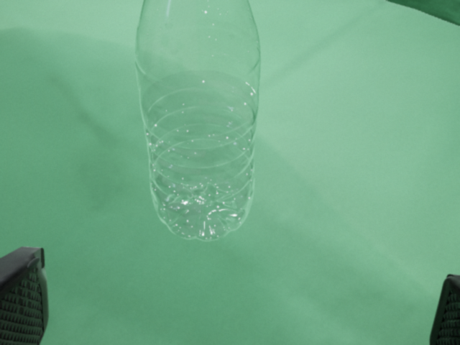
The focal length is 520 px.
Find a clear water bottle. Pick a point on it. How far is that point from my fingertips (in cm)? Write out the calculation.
Where the fingertips would meet: pixel (248, 301), depth: about 11.9 cm
Clear water bottle: pixel (198, 175), depth: about 26.0 cm
Ahead = object depth - fingertip depth = 26.0 - 11.9 = 14.1 cm
Right of the fingertips: about -2.0 cm
Down from the fingertips: about -2.8 cm
Straight-line distance = sqrt(ahead^2 + right^2 + down^2) = sqrt(14.1^2 + (-2.0)^2 + (-2.8)^2) = 14.5 cm
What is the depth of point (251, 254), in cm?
29.6
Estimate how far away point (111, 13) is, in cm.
51.6
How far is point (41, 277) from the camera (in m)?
0.118
